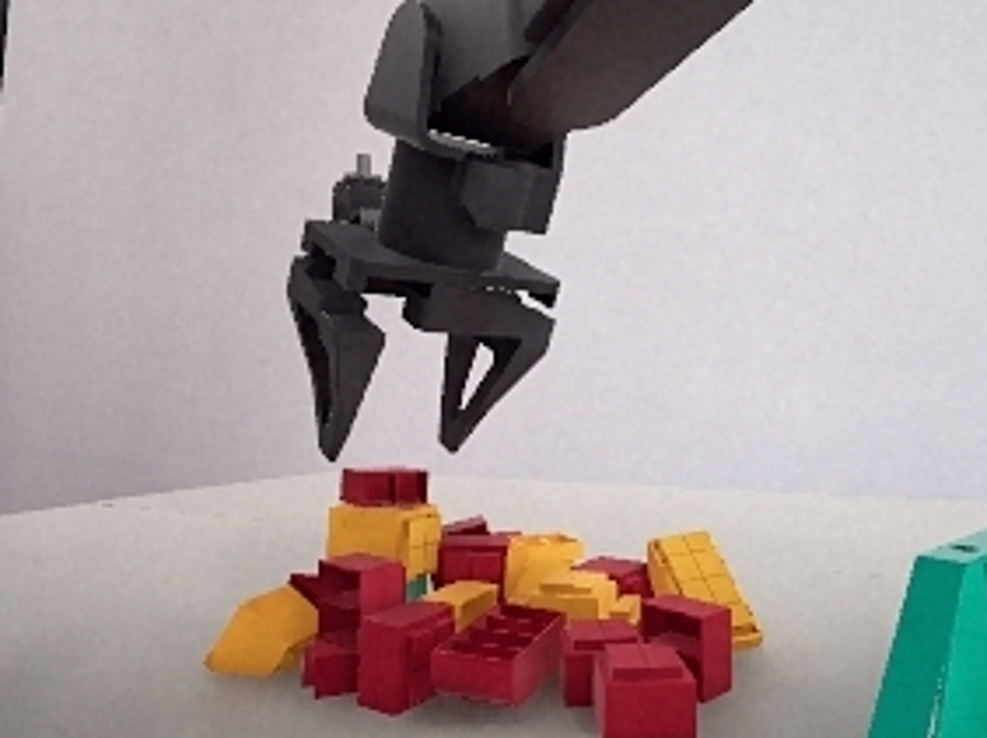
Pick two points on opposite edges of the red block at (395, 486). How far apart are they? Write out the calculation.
Real size ~ 4.0 cm
Opposite edges: (339, 486), (427, 486)
Apparent size = 427 - 339 = 88 px
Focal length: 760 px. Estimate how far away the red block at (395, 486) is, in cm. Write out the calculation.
Depth = focal length * real size / apparent size = 760 * 4.0 / 88 = 34.5 cm
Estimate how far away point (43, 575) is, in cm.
48.9
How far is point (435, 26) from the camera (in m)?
0.292
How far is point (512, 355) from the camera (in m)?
0.351
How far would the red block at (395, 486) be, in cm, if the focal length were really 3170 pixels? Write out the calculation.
Depth = focal length * real size / apparent size = 3170 * 4.0 / 88 = 144.1 cm
